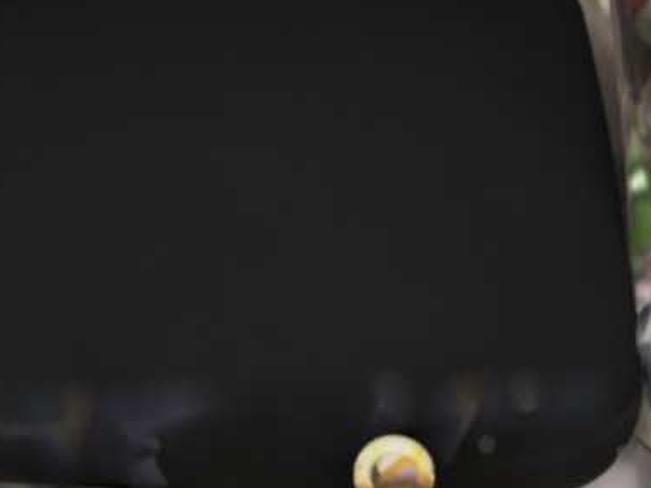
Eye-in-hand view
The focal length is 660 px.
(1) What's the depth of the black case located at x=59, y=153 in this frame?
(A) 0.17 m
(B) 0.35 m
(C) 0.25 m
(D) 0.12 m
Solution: (A)
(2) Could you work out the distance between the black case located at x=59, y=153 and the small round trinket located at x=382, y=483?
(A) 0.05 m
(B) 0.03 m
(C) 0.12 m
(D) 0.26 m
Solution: (C)
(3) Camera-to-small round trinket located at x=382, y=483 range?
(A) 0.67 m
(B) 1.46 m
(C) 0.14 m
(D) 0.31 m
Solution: (C)
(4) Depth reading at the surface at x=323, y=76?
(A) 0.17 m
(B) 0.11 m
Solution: (A)
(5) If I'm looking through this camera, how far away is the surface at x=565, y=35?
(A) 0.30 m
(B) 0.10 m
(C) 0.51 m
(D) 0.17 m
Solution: (D)
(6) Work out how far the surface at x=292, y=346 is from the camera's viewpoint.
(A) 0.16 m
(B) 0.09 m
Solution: (A)
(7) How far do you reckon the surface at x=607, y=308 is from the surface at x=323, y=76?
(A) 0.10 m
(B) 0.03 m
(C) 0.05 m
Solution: (A)
